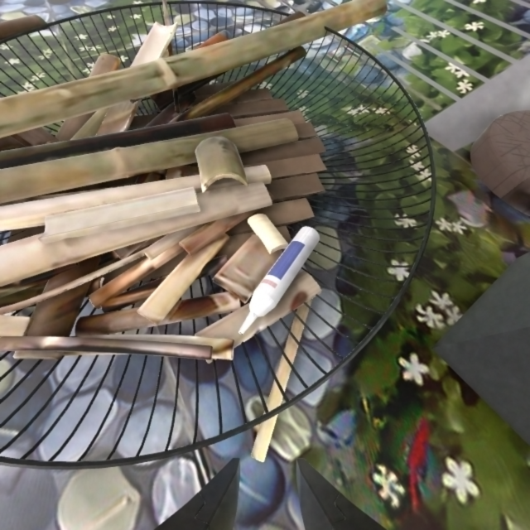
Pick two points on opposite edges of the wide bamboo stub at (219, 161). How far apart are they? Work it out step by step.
Actual span ≈ 3.8 cm
Edge pixels: (198, 166), (240, 158)
Span in the image = sqrt((240 - 198)^2 + (166 - 158)^2) = 43 px
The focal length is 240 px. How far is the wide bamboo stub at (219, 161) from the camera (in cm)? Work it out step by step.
Depth = focal length * actual span / span in the image = 240 * 3.8 / 43 = 21.2 cm
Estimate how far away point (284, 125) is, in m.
0.257
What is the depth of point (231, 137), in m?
0.238
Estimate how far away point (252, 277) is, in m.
0.174
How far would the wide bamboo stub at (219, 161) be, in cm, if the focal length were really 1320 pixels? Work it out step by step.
Depth = focal length * actual span / span in the image = 1320 * 3.8 / 43 = 116.7 cm
